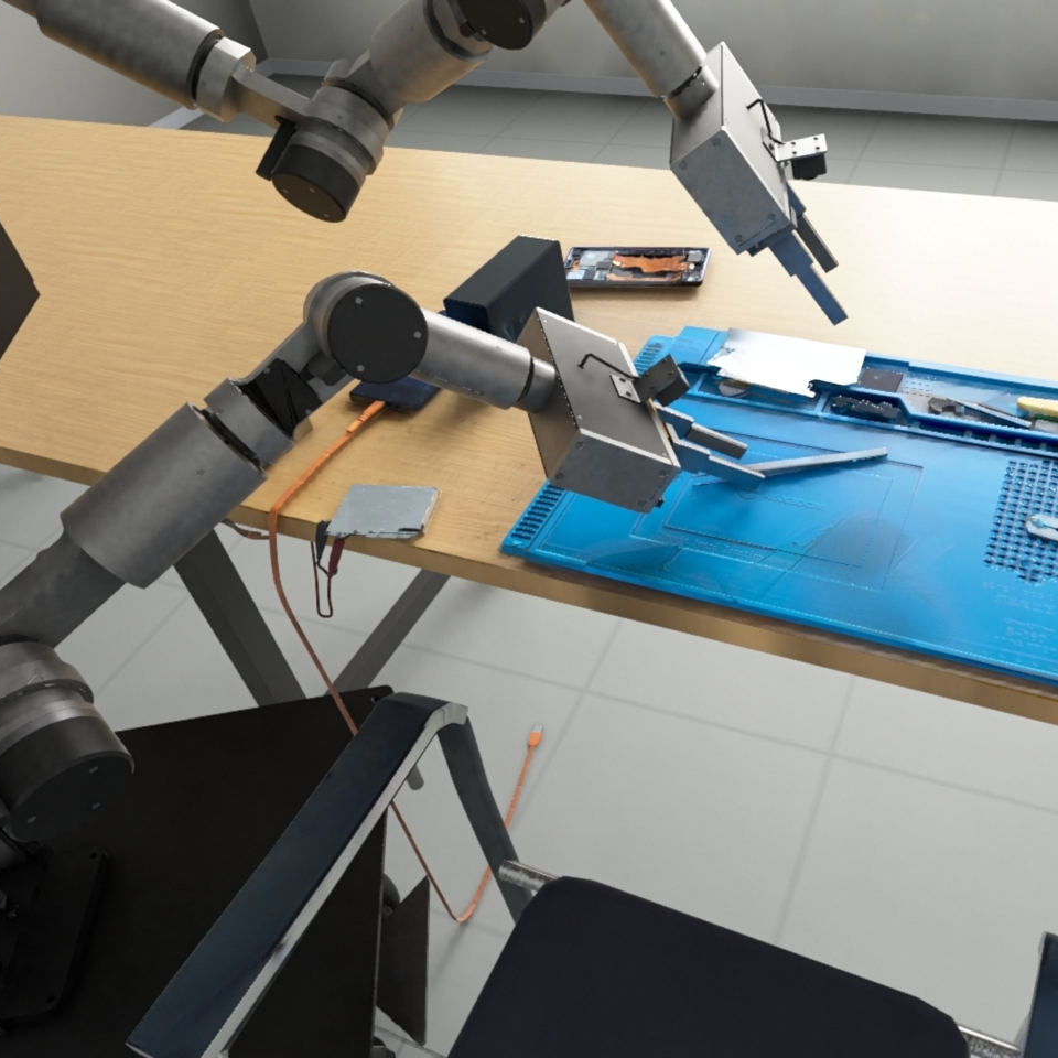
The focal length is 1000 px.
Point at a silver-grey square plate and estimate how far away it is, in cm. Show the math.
Pixel: (386, 519)
Endpoints: (337, 510), (434, 512)
Apparent span = sqrt((434 - 337)**2 + (512 - 510)**2) = 97 px
Actual span ~ 7.8 cm
Distance = focal length * actual span / apparent span = 1000 * 7.8 / 97 = 80.4 cm
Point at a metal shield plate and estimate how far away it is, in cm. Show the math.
Pixel: (781, 354)
Endpoints: (717, 353), (857, 377)
Apparent span = sqrt((857 - 717)**2 + (377 - 353)**2) = 142 px
Actual span ~ 12.6 cm
Distance = focal length * actual span / apparent span = 1000 * 12.6 / 142 = 88.7 cm
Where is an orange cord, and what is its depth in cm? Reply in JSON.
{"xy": [365, 416], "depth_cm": 88.2}
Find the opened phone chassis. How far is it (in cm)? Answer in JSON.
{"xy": [628, 268], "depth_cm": 103.7}
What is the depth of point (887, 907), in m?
1.283
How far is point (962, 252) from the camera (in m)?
1.003
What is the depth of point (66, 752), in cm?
48.9
